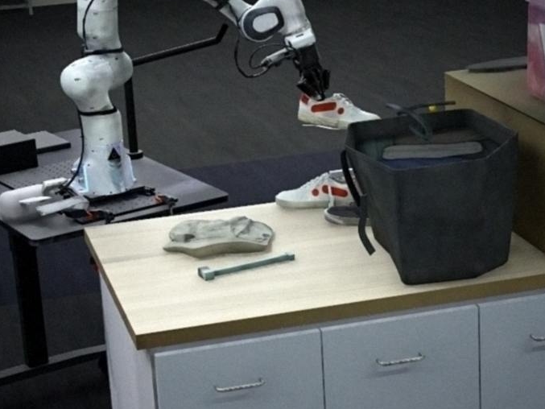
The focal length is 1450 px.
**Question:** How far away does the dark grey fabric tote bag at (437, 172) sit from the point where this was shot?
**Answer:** 3.21 metres

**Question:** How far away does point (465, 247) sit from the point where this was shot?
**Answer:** 3.27 metres

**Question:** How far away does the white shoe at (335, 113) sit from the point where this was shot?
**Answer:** 3.94 metres

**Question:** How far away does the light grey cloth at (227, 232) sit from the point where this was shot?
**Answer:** 3.64 metres

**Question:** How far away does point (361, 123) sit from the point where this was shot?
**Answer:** 3.53 metres

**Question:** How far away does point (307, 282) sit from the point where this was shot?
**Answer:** 3.35 metres

